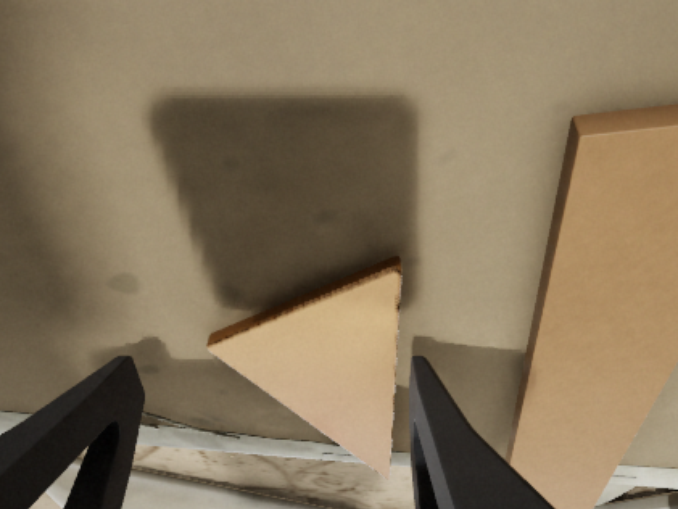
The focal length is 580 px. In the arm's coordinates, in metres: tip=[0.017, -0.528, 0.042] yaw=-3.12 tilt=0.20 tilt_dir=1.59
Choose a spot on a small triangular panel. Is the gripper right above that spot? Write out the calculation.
Small triangular panel: at (324, 340)
Spot straight below the gripper: (277, 347)
Gap right in the picture ≈ 0.011 m
Gap up in the picture ≈ 0.003 m
Picture right, in the arm's axes = (cos(yaw), sin(yaw)) = (cos(-3.12), sin(-3.12)) = (-1.000, -0.022)
Picture up, in the arm's axes = (-sin(yaw), cos(yaw)) = (0.022, -1.000)
Move = gap right · picture right + gap up · picture up = 0.011 · (-1.000, -0.022) + 0.003 · (0.022, -1.000) = (-0.011, -0.003) m
New position = tip + move = (0.017, -0.528) + (-0.011, -0.003) = (0.006, -0.531) m
Distance to move = √((-0.011)² + (-0.003)²) = 0.011 m
Lined up (within 0.02 m)? 0.011 < 0.02, so yes
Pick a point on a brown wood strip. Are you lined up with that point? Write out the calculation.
Brown wood strip: at (599, 369)
Spot straight below the gripper: (277, 347)
Gap right in the picture ≈ 0.080 m
Gap up in the picture ≈ -0.008 m
Picture right, in the arm's axes = (cos(yaw), sin(yaw)) = (cos(-3.12), sin(-3.12)) = (-1.000, -0.022)
Picture up, in the arm's axes = (-sin(yaw), cos(yaw)) = (0.022, -1.000)
Move = gap right · picture right + gap up · picture up = 0.080 · (-1.000, -0.022) + (-0.008) · (0.022, -1.000) = (-0.080, 0.006) m
New position = tip + move = (0.017, -0.528) + (-0.080, 0.006) = (-0.063, -0.522) m
Distance to move = √((-0.080)² + 0.006²) = 0.080 m
Lined up (within 0.02 m)? 0.080 ≥ 0.02, so no
